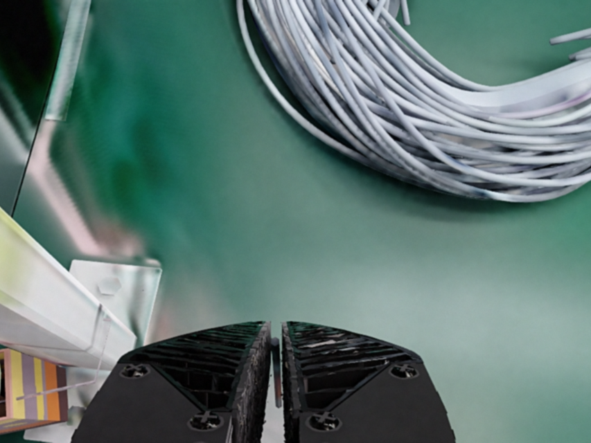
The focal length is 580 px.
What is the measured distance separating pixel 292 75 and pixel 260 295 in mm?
203

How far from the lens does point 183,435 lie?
87 mm

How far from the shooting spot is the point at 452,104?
1.543 feet

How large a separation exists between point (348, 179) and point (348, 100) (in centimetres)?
8.5

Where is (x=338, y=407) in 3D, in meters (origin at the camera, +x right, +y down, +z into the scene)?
(0.007, 0.031, 0.096)

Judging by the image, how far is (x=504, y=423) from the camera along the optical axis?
48.0cm

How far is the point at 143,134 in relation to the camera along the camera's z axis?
1.763ft

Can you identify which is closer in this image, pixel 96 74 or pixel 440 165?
pixel 440 165

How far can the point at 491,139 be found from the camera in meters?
0.46

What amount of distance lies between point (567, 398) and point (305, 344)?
0.45m

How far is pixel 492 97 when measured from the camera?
1.603 feet

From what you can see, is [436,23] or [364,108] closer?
[364,108]

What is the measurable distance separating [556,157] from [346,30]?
7.97 inches

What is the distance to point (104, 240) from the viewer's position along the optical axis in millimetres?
501

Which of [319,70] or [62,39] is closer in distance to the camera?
[319,70]

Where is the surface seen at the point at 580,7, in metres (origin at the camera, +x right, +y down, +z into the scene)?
(0.308, -0.231, 0.635)

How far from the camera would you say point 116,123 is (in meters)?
0.54
